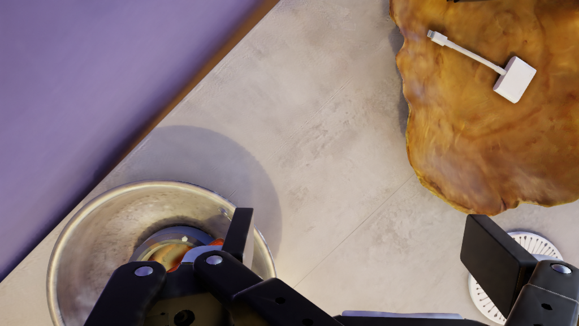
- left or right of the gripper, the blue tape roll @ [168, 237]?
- Left.
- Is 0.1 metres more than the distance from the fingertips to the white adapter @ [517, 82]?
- No.
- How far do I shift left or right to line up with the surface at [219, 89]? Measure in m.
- 0.100 metres to the left.
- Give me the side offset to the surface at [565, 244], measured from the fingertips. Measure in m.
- 0.270 metres to the right.
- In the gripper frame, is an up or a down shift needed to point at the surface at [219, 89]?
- Up.
